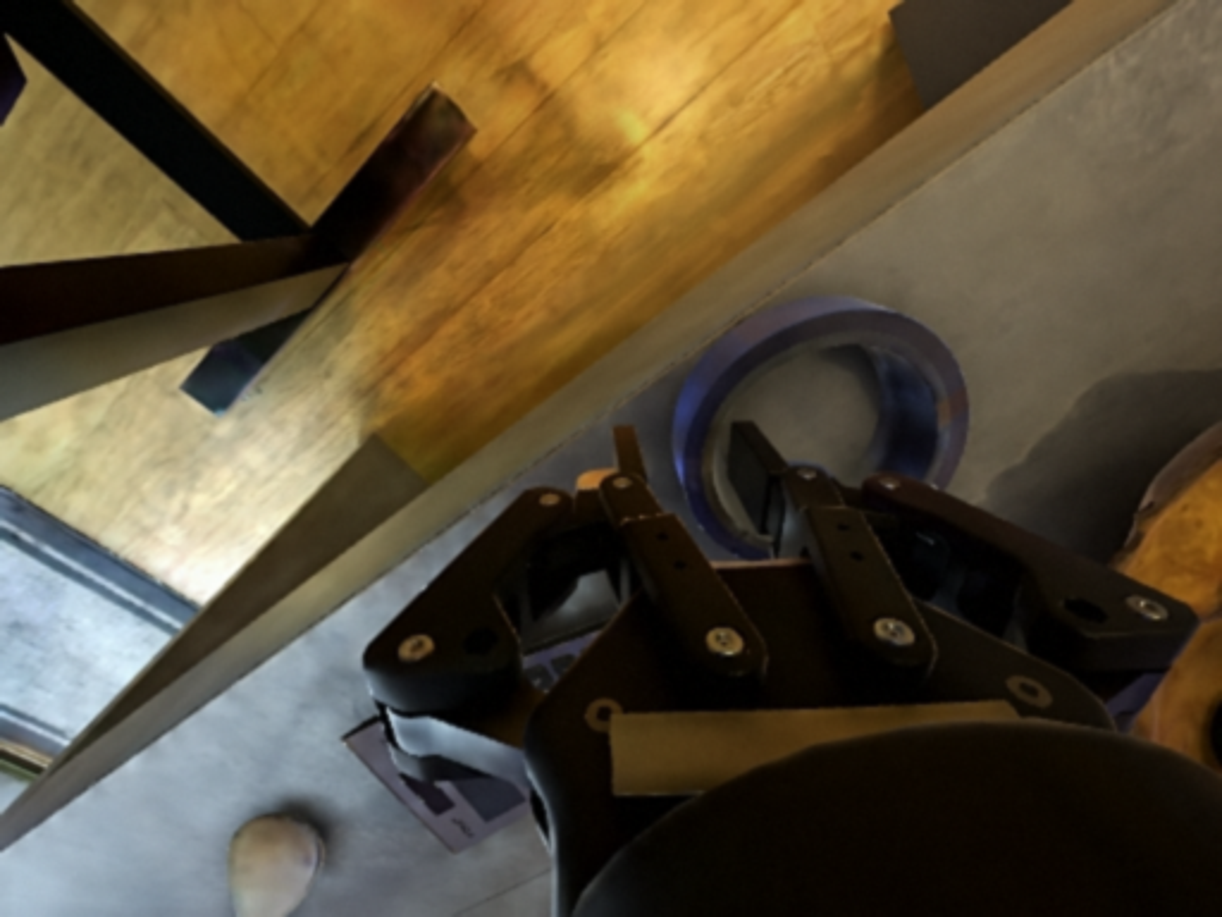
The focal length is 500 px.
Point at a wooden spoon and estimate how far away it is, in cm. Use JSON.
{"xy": [261, 868], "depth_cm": 29.0}
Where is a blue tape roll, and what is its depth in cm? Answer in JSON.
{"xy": [803, 325], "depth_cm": 14.7}
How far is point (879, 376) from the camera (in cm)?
18.0
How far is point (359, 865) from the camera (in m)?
0.303
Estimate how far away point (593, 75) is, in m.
0.750
